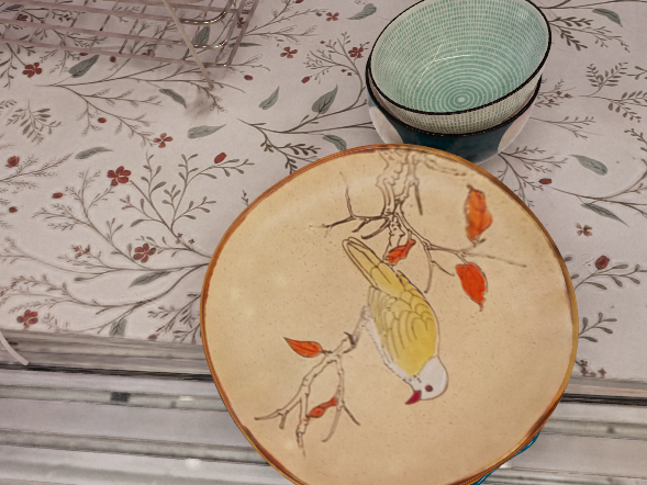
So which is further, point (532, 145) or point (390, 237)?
point (532, 145)

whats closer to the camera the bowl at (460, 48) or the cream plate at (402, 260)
the cream plate

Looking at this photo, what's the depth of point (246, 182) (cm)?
44.3 centimeters

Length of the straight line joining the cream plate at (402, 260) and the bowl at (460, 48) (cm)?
18.2 centimeters

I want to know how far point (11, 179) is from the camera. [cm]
46.9 centimeters

